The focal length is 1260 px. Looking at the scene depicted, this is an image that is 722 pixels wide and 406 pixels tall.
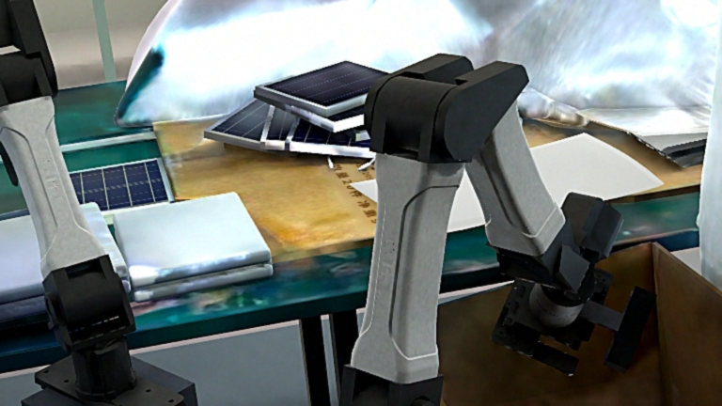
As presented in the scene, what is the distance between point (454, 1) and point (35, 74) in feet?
3.365

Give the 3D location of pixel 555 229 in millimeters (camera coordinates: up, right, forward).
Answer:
(-26, 189, 1231)

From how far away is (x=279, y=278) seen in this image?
5.491 ft

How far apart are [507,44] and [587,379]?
72.9 cm

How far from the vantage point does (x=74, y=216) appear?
1.404m

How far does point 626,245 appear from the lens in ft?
5.517

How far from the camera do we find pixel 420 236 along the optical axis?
3.555ft

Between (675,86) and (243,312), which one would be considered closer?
(243,312)

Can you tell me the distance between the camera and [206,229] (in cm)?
173.9

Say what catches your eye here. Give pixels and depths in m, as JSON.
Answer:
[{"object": "white rectangular slab", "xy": [215, 235], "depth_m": 1.717}, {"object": "black solar panel", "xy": [340, 81], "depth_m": 2.149}]

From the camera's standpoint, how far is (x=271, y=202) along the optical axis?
1.903 metres

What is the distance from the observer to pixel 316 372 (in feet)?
8.322

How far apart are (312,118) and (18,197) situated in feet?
1.666

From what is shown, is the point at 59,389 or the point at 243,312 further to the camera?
the point at 243,312

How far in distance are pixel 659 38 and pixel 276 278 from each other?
0.735 m

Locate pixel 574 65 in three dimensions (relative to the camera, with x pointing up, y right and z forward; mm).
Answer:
(224, 347, 2054)

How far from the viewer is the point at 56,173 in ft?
4.614

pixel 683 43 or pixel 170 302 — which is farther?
pixel 683 43
